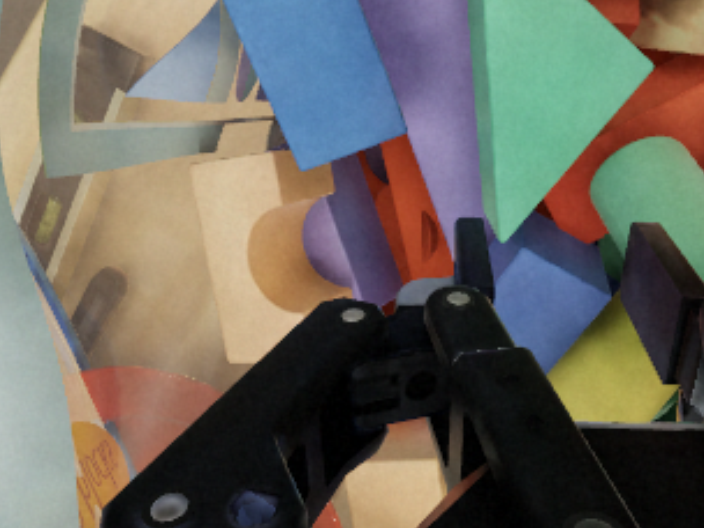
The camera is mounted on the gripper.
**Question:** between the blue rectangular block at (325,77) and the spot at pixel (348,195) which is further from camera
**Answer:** the spot at pixel (348,195)

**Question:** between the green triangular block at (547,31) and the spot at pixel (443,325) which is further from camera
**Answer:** the green triangular block at (547,31)

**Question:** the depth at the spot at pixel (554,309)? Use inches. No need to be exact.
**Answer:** 9 in

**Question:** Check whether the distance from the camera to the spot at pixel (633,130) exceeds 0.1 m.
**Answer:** yes

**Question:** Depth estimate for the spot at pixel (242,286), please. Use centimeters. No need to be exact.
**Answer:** 26 cm

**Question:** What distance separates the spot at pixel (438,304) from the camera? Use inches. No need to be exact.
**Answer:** 5 in

